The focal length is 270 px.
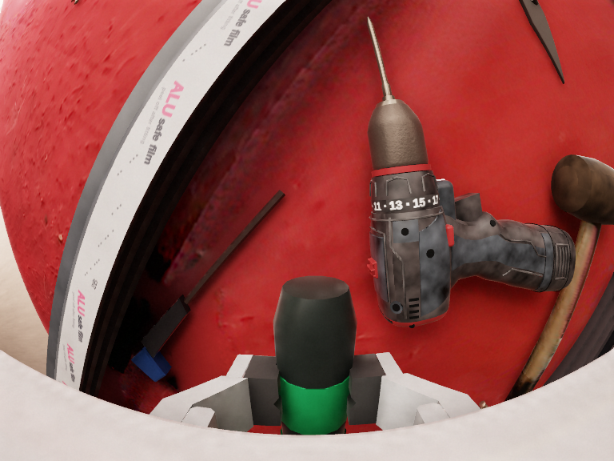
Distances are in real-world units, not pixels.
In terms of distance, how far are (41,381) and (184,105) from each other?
0.131m

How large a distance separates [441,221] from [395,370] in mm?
102

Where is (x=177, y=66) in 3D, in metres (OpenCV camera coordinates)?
(-0.069, -0.087, 0.117)

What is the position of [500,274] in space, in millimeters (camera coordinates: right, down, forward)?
(135, 31, 157)

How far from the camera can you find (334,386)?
0.218 ft

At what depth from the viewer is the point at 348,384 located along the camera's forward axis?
71mm

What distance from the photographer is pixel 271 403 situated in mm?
66

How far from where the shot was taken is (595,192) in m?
0.132

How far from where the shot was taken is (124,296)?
0.187 m

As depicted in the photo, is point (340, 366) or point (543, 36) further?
point (543, 36)

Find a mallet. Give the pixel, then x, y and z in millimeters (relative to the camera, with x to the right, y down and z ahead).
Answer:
[575, 177], at (221, -44, 146)

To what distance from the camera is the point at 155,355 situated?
0.666 ft

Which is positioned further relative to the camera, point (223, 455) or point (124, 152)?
point (124, 152)

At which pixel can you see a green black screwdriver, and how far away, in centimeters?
(318, 372), 6.5 centimeters

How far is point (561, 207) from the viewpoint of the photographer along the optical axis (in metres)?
0.168

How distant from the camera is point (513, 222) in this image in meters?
0.159

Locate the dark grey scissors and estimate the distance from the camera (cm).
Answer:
(537, 22), 15.0 cm

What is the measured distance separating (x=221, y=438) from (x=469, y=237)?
0.170 metres

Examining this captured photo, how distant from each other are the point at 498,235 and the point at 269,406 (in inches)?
6.61

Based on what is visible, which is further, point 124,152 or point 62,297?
point 62,297
